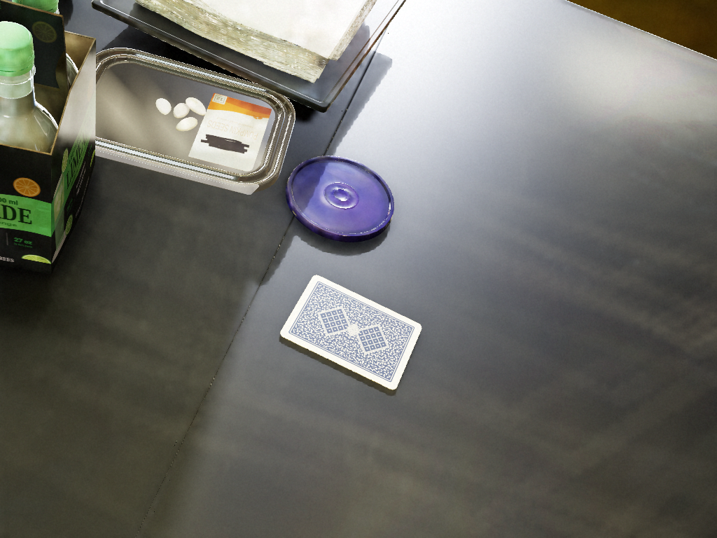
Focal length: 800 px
1. distance from camera to the black tray at (318,93)?
66.6 centimetres
2. distance from camera to the surface at (457,520)?
50.2 centimetres
3. distance from camera to the single playing card at (341,333)?
56.6 centimetres
4. distance from camera to the shallow plastic container at (240,123)?
67.0 centimetres
5. distance from camera to the round lid at (316,202)?
63.4 centimetres
6. distance from camera to the surface at (647,331)?
64.6 centimetres
7. Need depth of the surface at (229,164) from the camera.
63.8 centimetres
8. Checking: how far is the surface at (444,252) from my camera right now?
64.4 centimetres
